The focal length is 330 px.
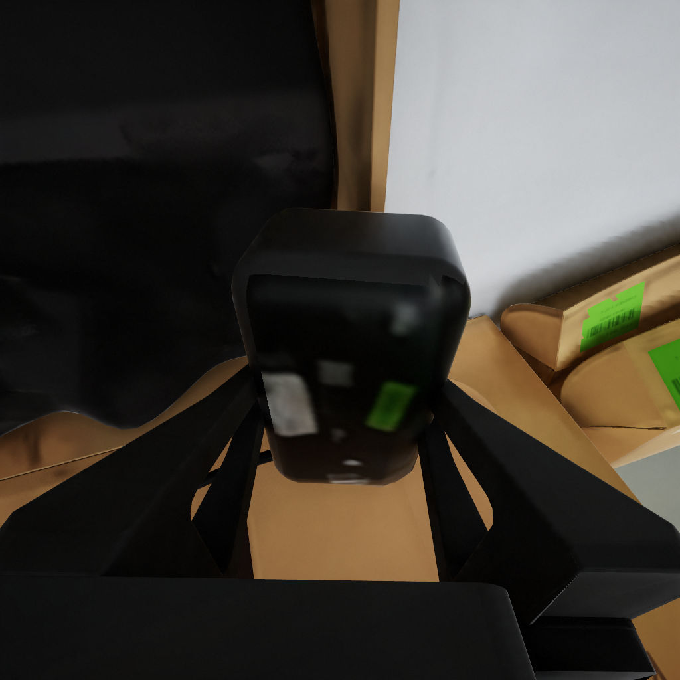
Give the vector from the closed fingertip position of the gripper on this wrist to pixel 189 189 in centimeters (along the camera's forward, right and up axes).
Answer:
(1.4, -6.2, 7.3)

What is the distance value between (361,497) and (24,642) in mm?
162

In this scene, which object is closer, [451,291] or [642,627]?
[451,291]

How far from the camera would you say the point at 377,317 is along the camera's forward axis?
7.3cm

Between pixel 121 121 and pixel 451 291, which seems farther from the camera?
pixel 121 121

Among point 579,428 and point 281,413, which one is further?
point 579,428

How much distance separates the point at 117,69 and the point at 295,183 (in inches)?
2.63

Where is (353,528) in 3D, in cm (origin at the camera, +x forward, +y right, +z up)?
(17.5, 0.7, -10.1)

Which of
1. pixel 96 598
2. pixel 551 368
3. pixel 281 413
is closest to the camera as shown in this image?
pixel 96 598

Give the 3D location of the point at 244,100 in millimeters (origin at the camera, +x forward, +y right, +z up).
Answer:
(117, -34, 87)

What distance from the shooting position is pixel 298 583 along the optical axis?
0.131ft

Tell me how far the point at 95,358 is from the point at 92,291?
0.042 m

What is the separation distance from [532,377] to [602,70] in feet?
0.664

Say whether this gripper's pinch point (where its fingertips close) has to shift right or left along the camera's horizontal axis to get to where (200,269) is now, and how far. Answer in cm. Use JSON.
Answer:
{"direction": "left", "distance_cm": 7.0}

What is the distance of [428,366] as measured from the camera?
82 mm

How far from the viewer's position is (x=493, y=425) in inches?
2.86

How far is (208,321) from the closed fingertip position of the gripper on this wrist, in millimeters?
108

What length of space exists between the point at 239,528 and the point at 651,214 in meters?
0.385

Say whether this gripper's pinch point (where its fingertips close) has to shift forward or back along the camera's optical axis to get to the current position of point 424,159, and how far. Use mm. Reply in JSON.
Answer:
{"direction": "forward", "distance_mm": 65}

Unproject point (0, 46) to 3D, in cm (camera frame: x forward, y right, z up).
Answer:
(9.3, -9.7, 8.4)

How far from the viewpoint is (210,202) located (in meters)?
0.140

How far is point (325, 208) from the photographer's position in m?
0.159

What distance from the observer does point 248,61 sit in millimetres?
111

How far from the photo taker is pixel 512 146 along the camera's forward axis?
0.194m

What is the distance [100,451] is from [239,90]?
203 mm

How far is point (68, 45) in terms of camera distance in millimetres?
95

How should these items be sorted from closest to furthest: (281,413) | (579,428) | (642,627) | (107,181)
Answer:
(281,413) < (107,181) < (642,627) < (579,428)
